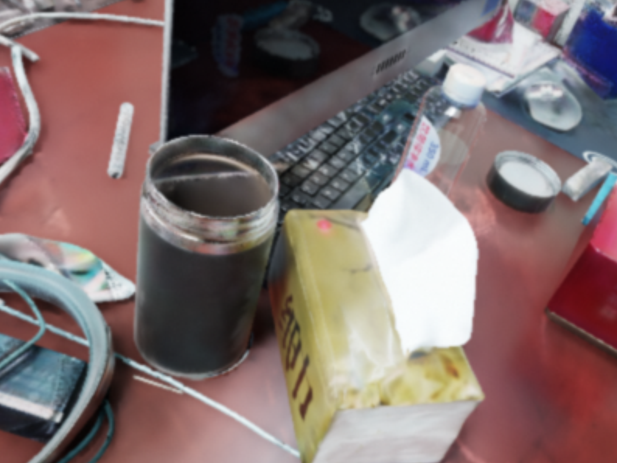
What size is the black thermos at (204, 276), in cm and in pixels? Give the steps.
Physical span: about 16.8 cm
Endpoints: (198, 380), (213, 135)
Span in the image = sqrt((213 - 198)^2 + (380 - 135)^2) = 245 px
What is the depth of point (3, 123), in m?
0.568
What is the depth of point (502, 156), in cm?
75.5
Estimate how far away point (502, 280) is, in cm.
63.6
